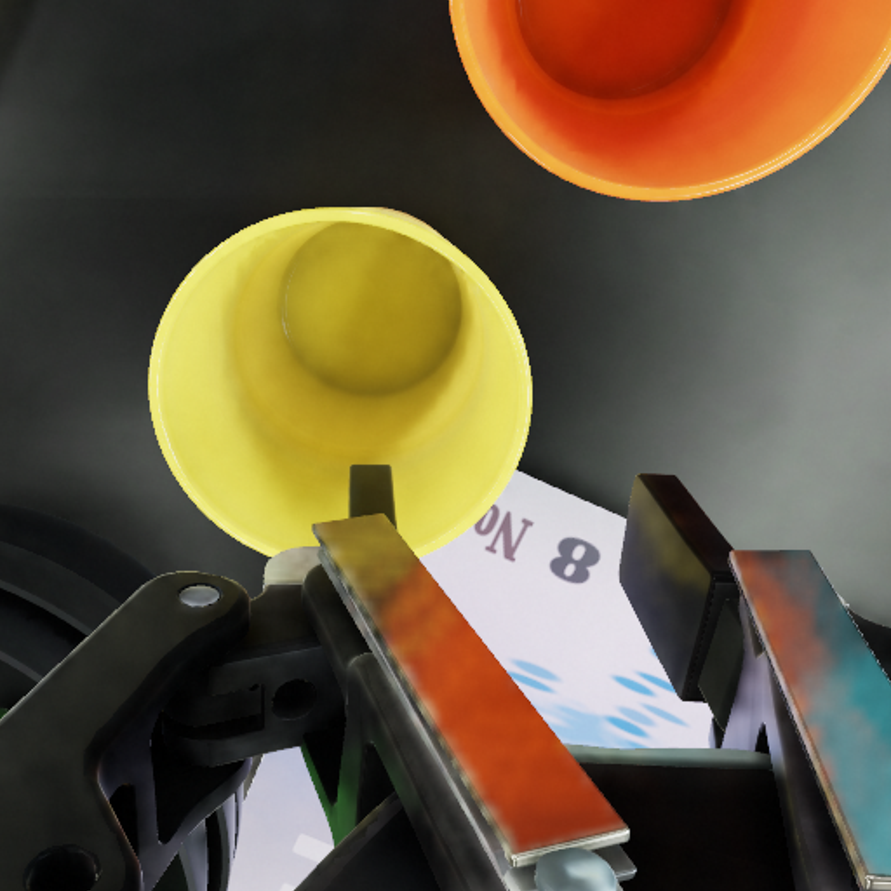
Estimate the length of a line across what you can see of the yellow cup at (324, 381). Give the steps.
Physical span ≈ 7.7 cm
Edges: (147, 379), (530, 384)
Span in the image = √((530 - 147)² + (384 - 379)²) = 383 px
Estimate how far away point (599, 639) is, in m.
0.300
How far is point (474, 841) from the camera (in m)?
0.078
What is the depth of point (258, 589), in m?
0.315
